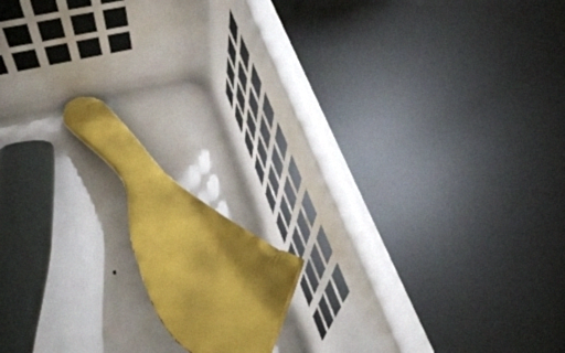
Query: Which is closer to where the photo was taken from, the spot at (245, 49) or the spot at (100, 286)? Reply in plain English.
Result: Between the spot at (245, 49) and the spot at (100, 286), the one that comes first in depth is the spot at (100, 286).
Query: the depth at the spot at (544, 204) (centimetres)? Round it. Reply in plain English.
Result: The spot at (544, 204) sits 40 cm from the camera.
Query: So how far away from us is the spot at (161, 35) in this picture (centimetres)? Round it. Reply in plain English.
Result: The spot at (161, 35) sits 39 cm from the camera.
Query: How far is the spot at (227, 276) from where the picture was taken (centimetres)? Round it. Reply in plain English.
Result: The camera is separated from the spot at (227, 276) by 29 cm.
Query: In this image, which is closer: the spot at (456, 255) or the spot at (515, 39)? Reply in plain English.
Result: Looking at the spot at (456, 255) and the spot at (515, 39), what sits nearer the lens is the spot at (456, 255).
Query: Can you estimate how far the spot at (227, 276) is from the spot at (245, 49) (centimetres)? Round it. Reply in plain English.
Result: The segment joining the spot at (245, 49) and the spot at (227, 276) has a length of 20 cm.
Query: what's the real distance the spot at (161, 35) to the spot at (100, 286)
Answer in centimetres. Round it. Reply in plain English.
Result: The distance of the spot at (161, 35) from the spot at (100, 286) is about 15 cm.
